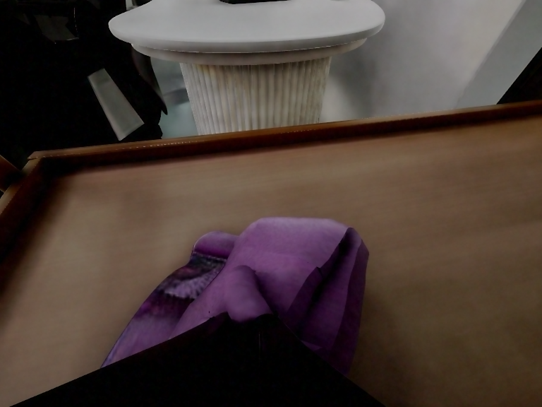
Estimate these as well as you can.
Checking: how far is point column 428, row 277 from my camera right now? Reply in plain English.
15.2 centimetres from the camera.
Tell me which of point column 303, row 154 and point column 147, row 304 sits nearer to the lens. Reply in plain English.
Closer: point column 147, row 304
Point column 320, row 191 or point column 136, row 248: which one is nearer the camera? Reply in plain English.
Point column 136, row 248 is closer to the camera.
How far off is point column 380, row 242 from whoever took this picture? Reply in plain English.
It's 17.0 centimetres away.
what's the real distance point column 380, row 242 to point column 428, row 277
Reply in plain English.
I get 3.8 centimetres.
